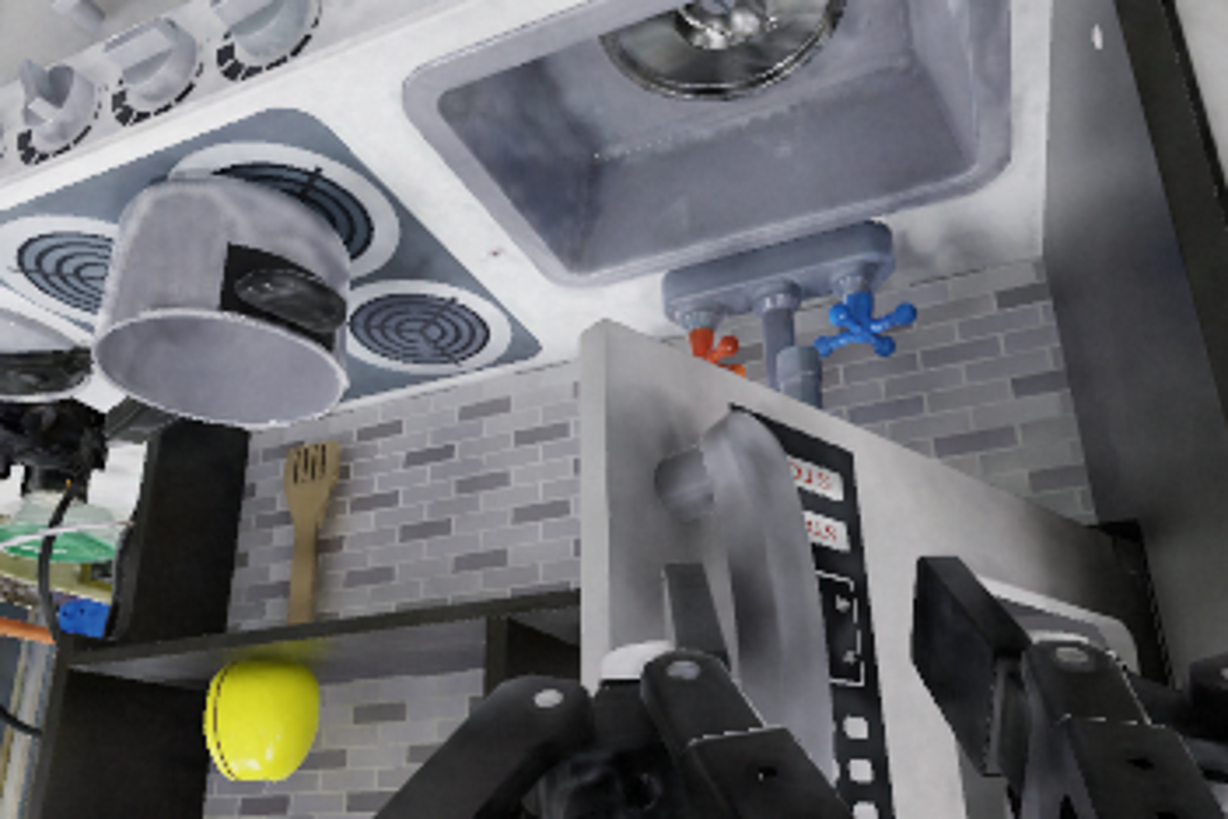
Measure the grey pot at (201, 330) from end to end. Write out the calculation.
Actual size ≈ 11.9 cm
Edge pixels: (98, 309), (349, 309)
Apparent size = 349 - 98 = 251 px
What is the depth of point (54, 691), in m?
0.573
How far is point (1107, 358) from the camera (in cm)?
37.7
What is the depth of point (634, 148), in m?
0.537
